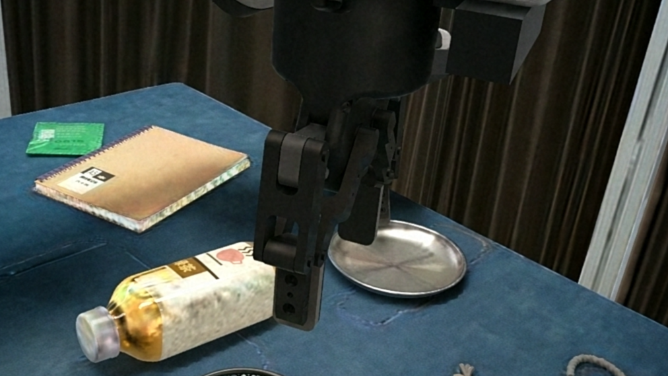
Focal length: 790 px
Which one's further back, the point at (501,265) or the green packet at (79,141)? The green packet at (79,141)
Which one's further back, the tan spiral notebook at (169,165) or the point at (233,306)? The tan spiral notebook at (169,165)
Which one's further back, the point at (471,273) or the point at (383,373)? The point at (471,273)
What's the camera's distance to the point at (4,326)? Around 64.8 cm
